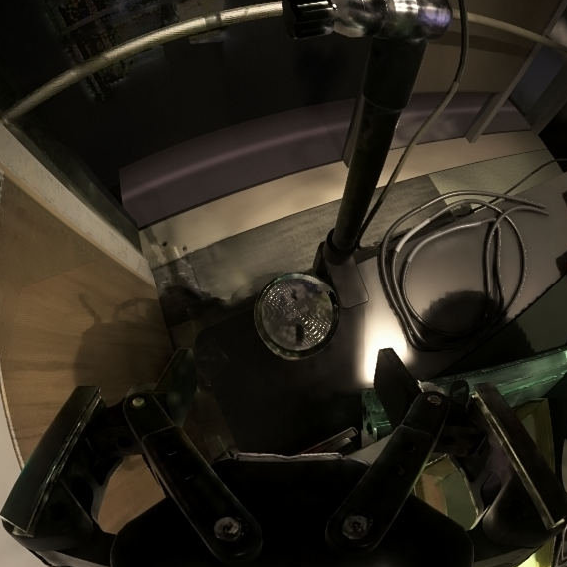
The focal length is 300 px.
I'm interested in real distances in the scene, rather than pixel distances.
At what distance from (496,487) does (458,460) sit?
20 millimetres

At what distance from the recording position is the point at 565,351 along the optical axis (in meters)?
0.210

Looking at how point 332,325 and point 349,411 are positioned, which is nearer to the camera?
point 332,325

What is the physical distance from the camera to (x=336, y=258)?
0.858 ft

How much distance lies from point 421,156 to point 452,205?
1.461 metres

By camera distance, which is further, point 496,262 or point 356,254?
point 356,254

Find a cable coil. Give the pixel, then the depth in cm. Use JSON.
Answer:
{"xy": [405, 307], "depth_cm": 26.2}

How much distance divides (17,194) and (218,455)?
44.06 inches

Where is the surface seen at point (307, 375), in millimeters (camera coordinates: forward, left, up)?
(258, -22, -82)

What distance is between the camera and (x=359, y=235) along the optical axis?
9.33 inches

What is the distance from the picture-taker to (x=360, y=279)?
0.906 feet

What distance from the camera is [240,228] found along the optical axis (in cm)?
132.1

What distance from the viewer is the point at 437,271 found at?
28.4 centimetres

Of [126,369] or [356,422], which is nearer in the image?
[356,422]

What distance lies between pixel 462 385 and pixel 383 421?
7.2 cm

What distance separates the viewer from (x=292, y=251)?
50.94 inches

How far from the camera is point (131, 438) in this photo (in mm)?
83

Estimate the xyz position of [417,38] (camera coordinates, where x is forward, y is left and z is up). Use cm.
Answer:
(8.2, -5.4, 9.8)

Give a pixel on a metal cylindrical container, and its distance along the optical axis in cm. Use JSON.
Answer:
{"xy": [287, 304], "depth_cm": 20.5}
